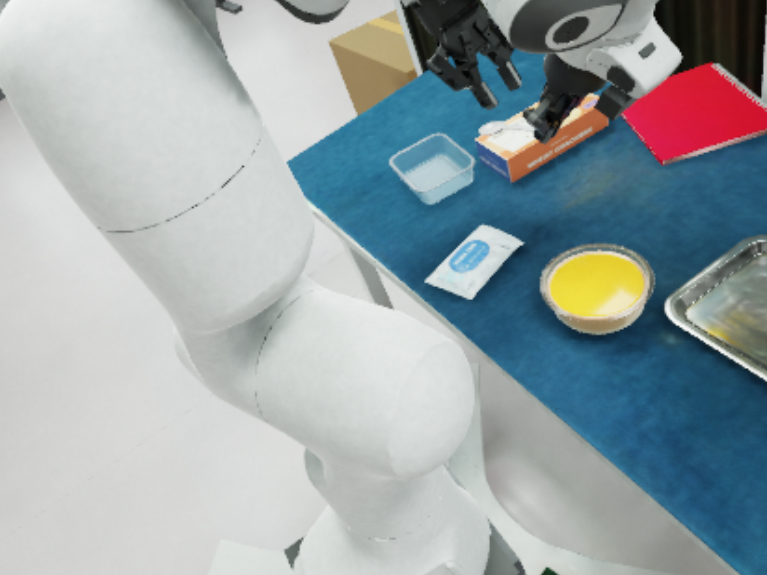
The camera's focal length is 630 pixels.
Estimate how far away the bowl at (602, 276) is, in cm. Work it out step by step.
Real size ≈ 12.8 cm
Edge pixels: (562, 321), (632, 251)
Size in the image = √((632 - 562)² + (321 - 251)²) = 99 px
Distance = focal length × real size / size in the image = 630 × 12.8 / 99 = 81.5 cm
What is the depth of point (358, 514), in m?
0.525
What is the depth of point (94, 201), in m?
0.306
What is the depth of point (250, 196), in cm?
32.4
